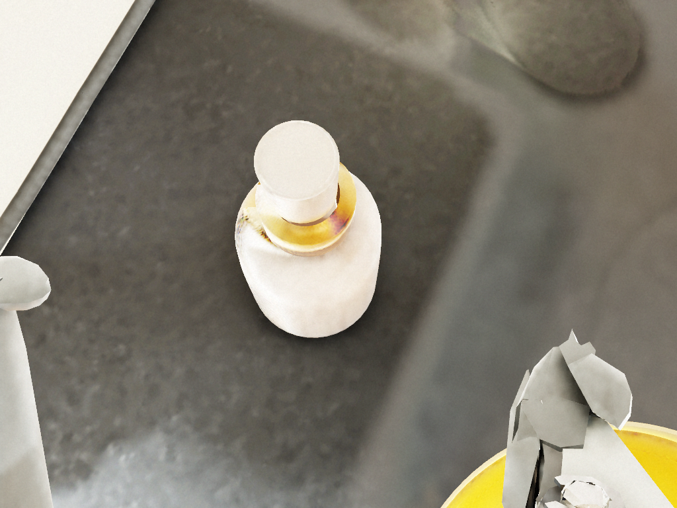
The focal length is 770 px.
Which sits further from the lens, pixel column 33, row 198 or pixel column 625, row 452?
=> pixel column 33, row 198
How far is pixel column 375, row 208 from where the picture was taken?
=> approximately 178 millimetres
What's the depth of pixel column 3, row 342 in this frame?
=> approximately 106 millimetres
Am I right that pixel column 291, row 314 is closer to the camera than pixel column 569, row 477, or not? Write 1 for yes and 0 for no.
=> 0
